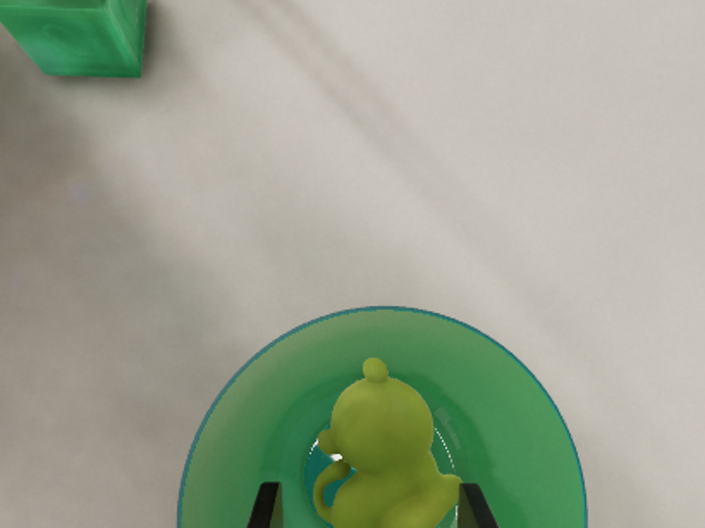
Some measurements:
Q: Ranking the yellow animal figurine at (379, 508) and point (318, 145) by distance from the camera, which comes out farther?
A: point (318, 145)
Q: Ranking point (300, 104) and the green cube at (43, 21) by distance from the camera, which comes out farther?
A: point (300, 104)
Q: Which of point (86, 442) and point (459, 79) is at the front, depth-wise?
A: point (86, 442)
